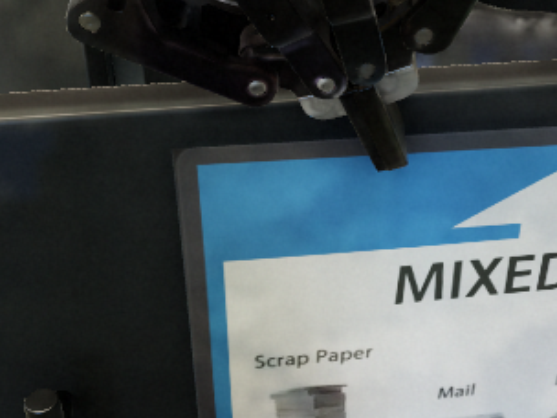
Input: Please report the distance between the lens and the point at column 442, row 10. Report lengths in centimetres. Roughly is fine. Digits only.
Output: 22
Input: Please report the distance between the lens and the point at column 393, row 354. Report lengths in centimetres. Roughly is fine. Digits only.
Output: 34
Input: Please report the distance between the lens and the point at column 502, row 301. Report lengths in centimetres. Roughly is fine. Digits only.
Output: 33
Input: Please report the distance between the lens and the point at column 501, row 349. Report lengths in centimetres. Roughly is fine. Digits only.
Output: 35
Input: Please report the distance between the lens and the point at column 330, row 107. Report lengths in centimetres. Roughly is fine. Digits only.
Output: 26
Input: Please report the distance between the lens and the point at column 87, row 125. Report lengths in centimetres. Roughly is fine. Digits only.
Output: 28
